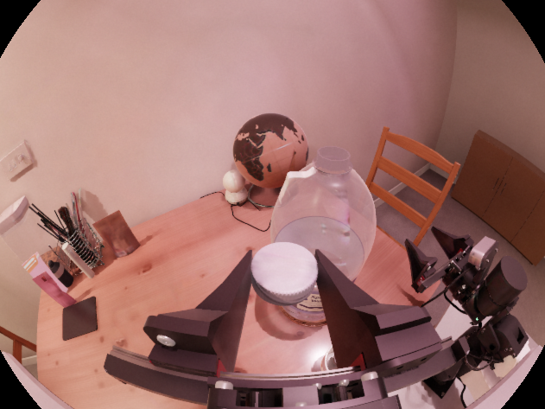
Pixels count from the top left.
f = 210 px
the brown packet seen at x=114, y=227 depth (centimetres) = 50.4
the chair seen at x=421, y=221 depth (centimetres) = 80.1
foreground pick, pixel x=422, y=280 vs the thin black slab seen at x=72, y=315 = pixel x=422, y=280
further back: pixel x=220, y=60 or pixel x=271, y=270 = pixel x=220, y=60
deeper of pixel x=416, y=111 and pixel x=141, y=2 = pixel x=416, y=111
